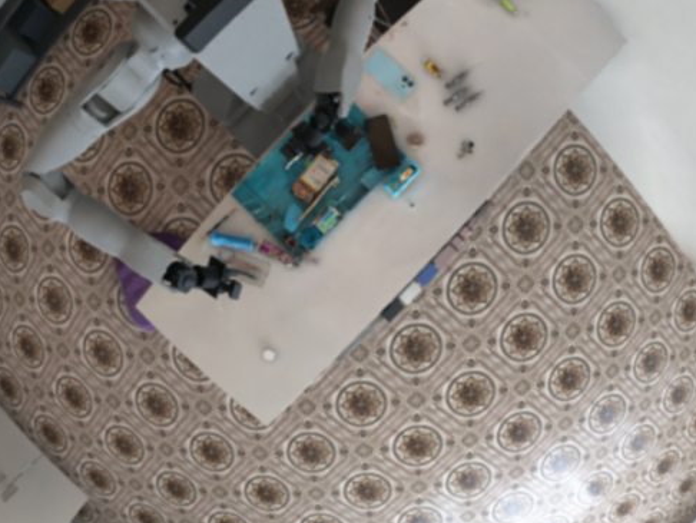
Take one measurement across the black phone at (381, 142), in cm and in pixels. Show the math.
True span ≈ 16.6 cm
Endpoints: (374, 116), (389, 168)
Span in pixels = √((389 - 374)² + (168 - 116)²) = 54 px
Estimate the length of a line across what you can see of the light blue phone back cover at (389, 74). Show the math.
True span ≈ 16.7 cm
Endpoints: (370, 57), (410, 93)
Span in pixels = √((410 - 370)² + (93 - 57)²) = 54 px
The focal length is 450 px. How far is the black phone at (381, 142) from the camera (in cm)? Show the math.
Depth = focal length · true span / span in pixels = 450 · 16.6 / 54 = 138.3 cm
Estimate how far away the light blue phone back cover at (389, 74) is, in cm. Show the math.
Depth = focal length · true span / span in pixels = 450 · 16.7 / 54 = 139.2 cm
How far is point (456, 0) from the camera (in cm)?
134.2
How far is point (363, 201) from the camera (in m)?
1.343
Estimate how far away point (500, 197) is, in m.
2.175
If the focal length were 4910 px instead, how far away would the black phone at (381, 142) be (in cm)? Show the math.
Depth = focal length · true span / span in pixels = 4910 · 16.6 / 54 = 1509.4 cm
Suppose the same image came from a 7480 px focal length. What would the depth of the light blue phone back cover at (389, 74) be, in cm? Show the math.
Depth = focal length · true span / span in pixels = 7480 · 16.7 / 54 = 2313.3 cm
